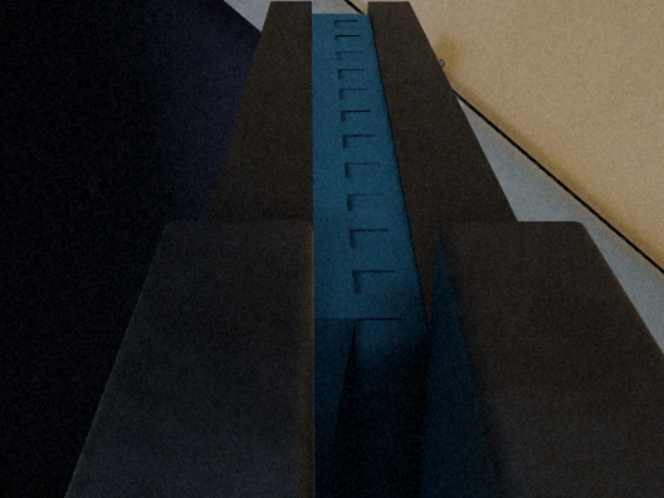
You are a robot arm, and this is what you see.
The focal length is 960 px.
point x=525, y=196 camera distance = 26.5 cm.
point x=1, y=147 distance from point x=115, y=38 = 4.9 cm.
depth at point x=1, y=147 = 28.4 cm.
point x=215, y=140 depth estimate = 28.0 cm.
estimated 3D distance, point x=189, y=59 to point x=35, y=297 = 8.9 cm.
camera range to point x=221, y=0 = 26.8 cm.
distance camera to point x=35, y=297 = 29.8 cm.
